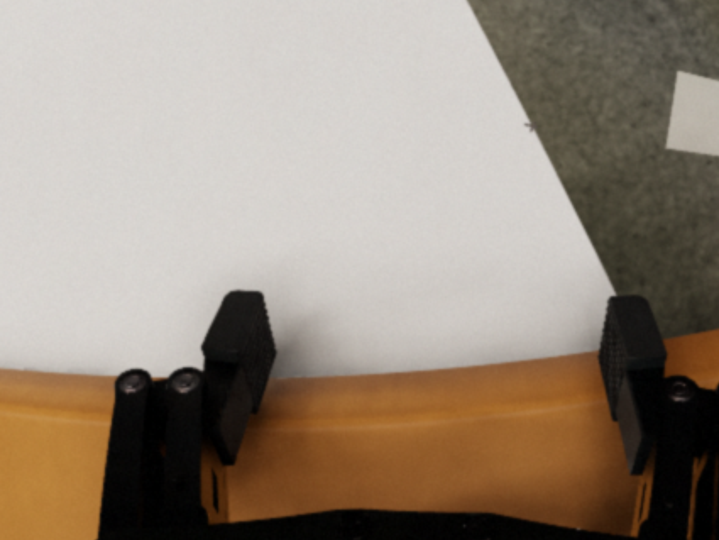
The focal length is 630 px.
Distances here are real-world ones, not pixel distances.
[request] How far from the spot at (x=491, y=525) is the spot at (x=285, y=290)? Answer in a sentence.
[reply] The spot at (x=491, y=525) lies at a distance from the spot at (x=285, y=290) of about 8.2 centimeters.
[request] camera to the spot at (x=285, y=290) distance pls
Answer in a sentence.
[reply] The estimated depth of the spot at (x=285, y=290) from the camera is 14.8 centimeters.
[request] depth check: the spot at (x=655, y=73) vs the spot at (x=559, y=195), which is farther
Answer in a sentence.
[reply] Given the spot at (x=655, y=73) and the spot at (x=559, y=195), the farther one from the lens is the spot at (x=655, y=73).
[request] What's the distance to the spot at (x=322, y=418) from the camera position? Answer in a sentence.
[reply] The camera's distance to the spot at (x=322, y=418) comes out to 13.0 centimeters.
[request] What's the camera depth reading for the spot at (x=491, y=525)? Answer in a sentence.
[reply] The camera sees the spot at (x=491, y=525) at a depth of 8.0 centimeters.
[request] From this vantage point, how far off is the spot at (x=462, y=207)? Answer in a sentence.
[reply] Measured from the camera, the spot at (x=462, y=207) is 14.1 centimeters away.
